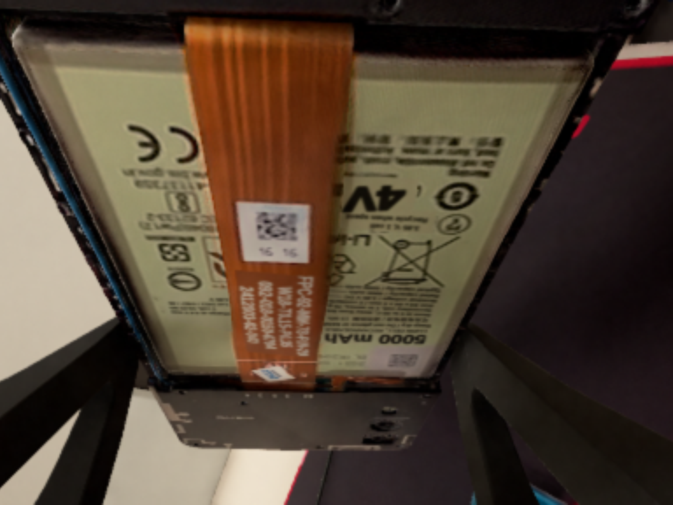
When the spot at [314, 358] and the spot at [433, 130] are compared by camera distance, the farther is the spot at [314, 358].
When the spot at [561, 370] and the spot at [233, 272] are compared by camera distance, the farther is the spot at [561, 370].
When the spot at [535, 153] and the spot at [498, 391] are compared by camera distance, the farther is the spot at [498, 391].
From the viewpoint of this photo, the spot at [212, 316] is 4 inches away.
